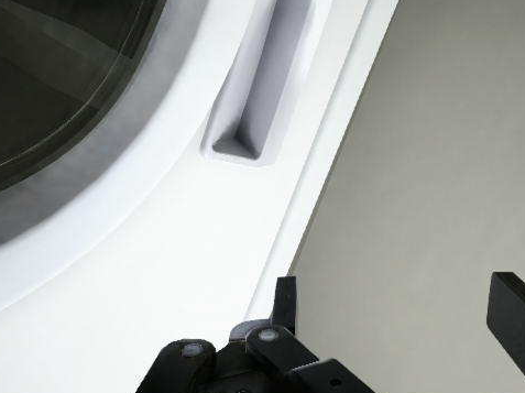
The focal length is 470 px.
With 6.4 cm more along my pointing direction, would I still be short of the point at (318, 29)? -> Yes
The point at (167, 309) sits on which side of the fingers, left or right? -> Left
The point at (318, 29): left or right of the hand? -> Left
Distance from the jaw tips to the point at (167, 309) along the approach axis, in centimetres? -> ~7.8 cm
